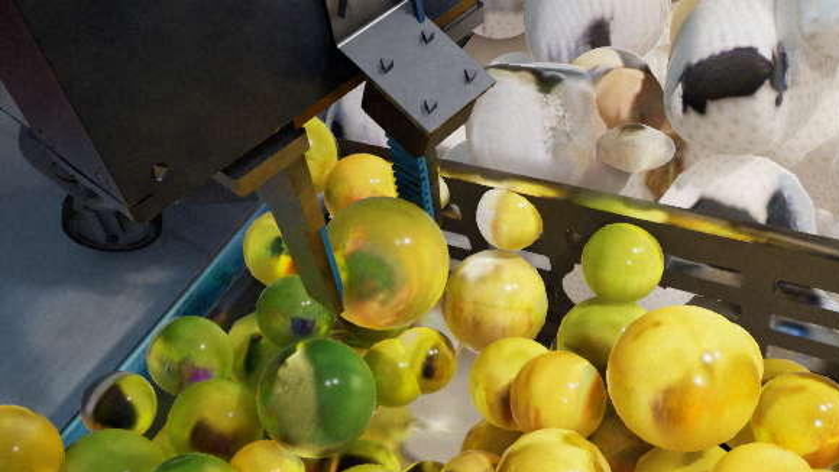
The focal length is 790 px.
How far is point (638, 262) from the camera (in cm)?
36.4
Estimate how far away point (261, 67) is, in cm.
19.3
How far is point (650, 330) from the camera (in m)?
0.309
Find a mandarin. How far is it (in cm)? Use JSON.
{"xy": [125, 400], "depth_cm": 41.1}
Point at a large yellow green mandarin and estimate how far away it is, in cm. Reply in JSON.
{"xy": [389, 239], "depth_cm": 28.4}
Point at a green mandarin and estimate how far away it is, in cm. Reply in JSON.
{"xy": [334, 401], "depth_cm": 37.9}
